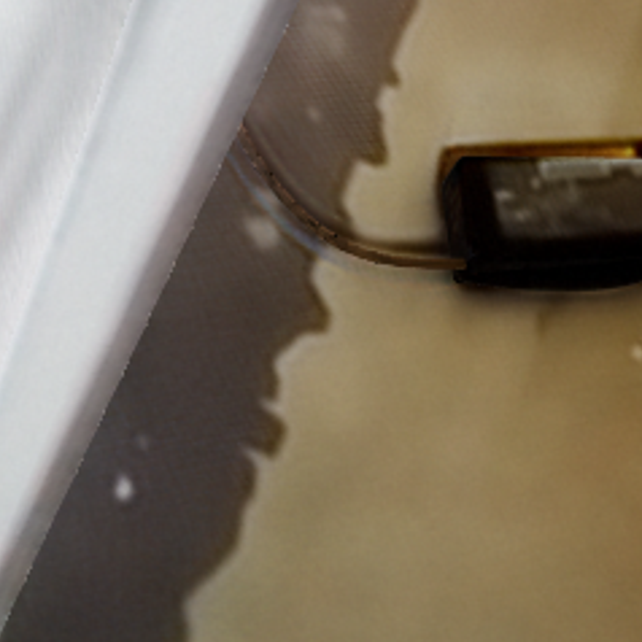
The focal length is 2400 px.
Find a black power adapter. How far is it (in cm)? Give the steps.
Location: (621, 209)
Edges: (610, 159), (610, 287)
Apparent size = 287 - 159 = 128 px
Actual size ~ 6.0 cm
Distance from the camera = focal length * actual size / apparent size = 2400 * 6.0 / 128 = 112.5 cm
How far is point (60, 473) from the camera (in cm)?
69.1
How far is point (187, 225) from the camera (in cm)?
55.9
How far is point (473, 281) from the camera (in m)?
1.07
